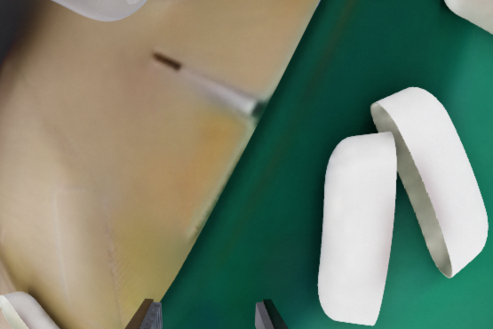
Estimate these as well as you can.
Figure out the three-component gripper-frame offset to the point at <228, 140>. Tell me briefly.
Roughly 1.1 cm to the right, 7.9 cm up and 5.1 cm forward.
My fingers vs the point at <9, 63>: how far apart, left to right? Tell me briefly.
Looks like 23.4 cm to the left.
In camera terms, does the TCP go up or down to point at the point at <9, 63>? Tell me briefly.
Camera frame says up.
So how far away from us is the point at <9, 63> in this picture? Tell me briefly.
The point at <9, 63> sits about 26.1 cm away.
